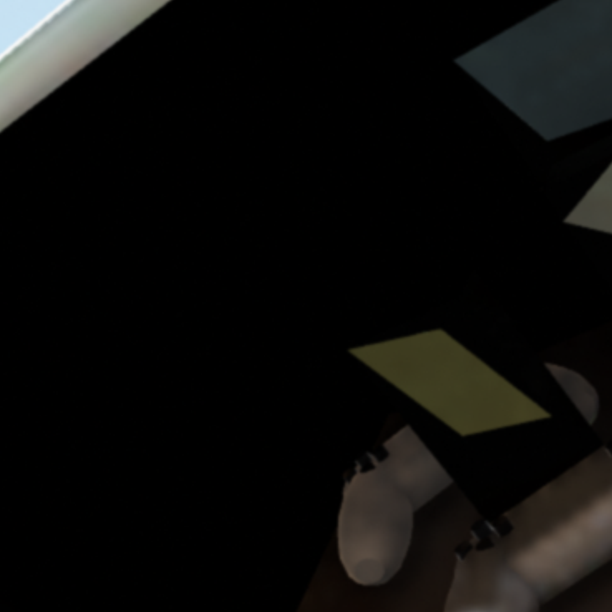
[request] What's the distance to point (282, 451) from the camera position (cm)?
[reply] about 77.2 cm
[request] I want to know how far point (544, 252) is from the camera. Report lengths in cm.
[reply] about 74.3 cm
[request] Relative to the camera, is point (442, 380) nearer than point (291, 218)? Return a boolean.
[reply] true
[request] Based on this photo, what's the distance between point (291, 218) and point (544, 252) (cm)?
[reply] about 15.4 cm
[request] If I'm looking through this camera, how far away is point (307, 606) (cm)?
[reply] about 70.5 cm
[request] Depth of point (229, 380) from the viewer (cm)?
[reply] about 78.3 cm
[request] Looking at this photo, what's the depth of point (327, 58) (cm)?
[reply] about 73.8 cm
